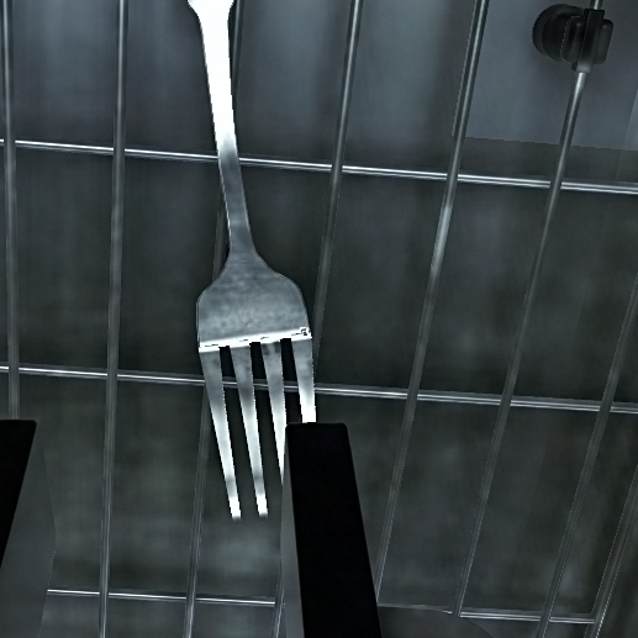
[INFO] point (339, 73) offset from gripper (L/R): 3.7 cm right
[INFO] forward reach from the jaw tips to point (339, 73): 16.5 cm
